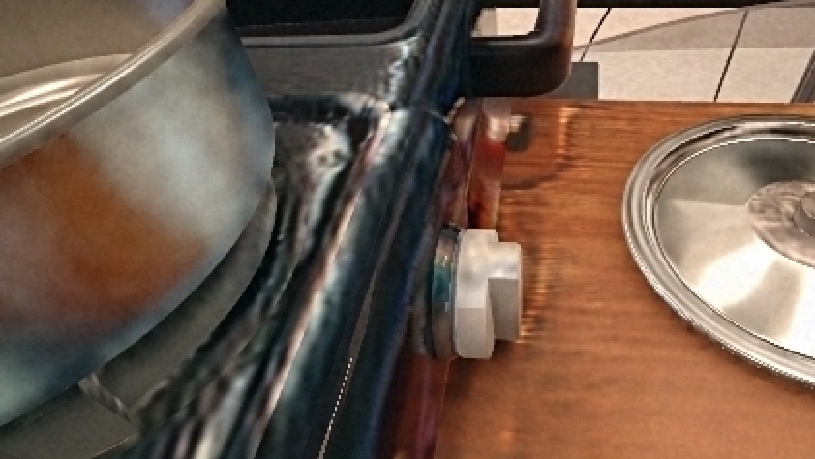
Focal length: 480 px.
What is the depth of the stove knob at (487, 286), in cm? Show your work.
Physical span: about 2.6 cm
Opposite edges: (487, 230), (487, 360)
Span in pixels = 360 - 230 = 130 px
Depth = focal length * physical span / span in pixels = 480 * 2.6 / 130 = 9.6 cm
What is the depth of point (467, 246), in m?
0.095
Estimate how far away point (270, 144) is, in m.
0.075
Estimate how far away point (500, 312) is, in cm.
10.1
